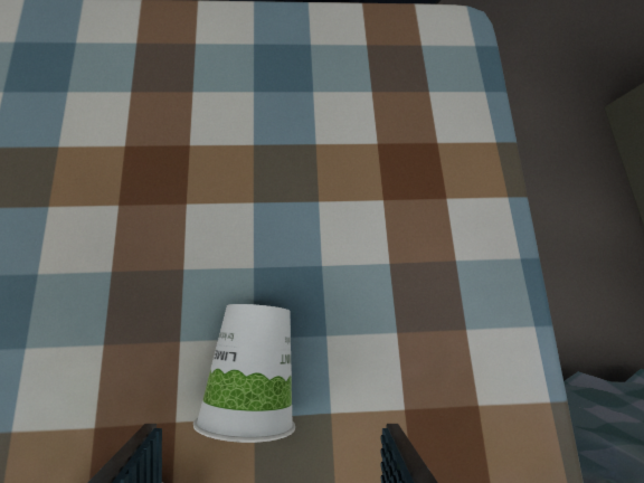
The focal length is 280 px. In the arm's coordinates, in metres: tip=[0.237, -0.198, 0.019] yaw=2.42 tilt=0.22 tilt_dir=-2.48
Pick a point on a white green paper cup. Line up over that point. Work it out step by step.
White green paper cup: pixel (261, 404)
Going straight down, the gripper lands at: (278, 387)
Gap right in the picture ≈ -0.011 m
Gap up in the picture ≈ -0.007 m
Picture right, in the arm's axes = (cos(yaw), sin(yaw)) = (cos(2.42), sin(2.42)) = (-0.751, 0.661)
Picture up, in the arm's axes = (-sin(yaw), cos(yaw)) = (-0.661, -0.751)
Move = gap right * picture right + gap up * picture up = -0.011 * (-0.751, 0.661) + (-0.007) * (-0.661, -0.751) = (0.013, -0.002) m
Target = tip + move = (0.237, -0.198) + (0.013, -0.002) = (0.250, -0.200) m
Distance to move = sqrt(0.013^2 + (-0.002)^2) = 0.013 m
Lined up before moving (within 0.02 m)? 0.013 < 0.02, so yes
